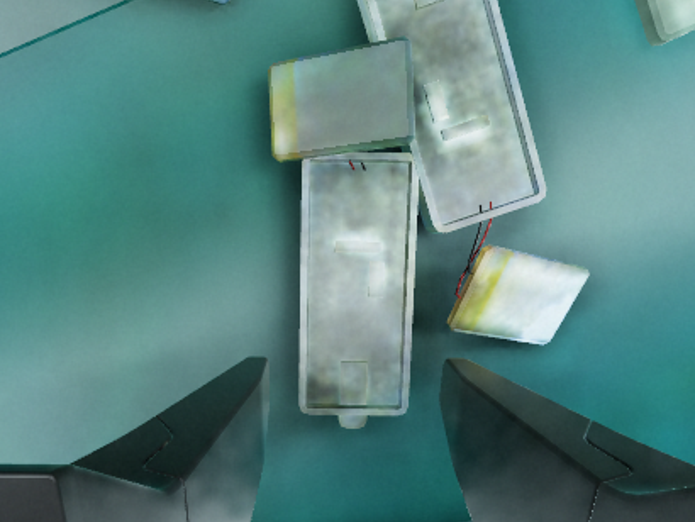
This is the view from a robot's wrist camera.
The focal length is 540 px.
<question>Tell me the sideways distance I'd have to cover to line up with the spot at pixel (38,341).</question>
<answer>Left by 0.076 metres</answer>
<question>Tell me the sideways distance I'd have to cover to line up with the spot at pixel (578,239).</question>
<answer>Right by 0.055 metres</answer>
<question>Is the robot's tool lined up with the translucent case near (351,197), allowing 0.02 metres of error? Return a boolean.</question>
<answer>False</answer>
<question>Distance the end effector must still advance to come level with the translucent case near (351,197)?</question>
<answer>About 0.025 metres</answer>
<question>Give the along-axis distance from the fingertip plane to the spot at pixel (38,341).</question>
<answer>About 0.023 metres</answer>
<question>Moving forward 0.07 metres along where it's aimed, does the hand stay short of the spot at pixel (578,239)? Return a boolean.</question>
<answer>False</answer>
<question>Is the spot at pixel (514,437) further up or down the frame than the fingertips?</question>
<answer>Down</answer>
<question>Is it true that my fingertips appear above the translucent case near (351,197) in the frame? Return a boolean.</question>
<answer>False</answer>
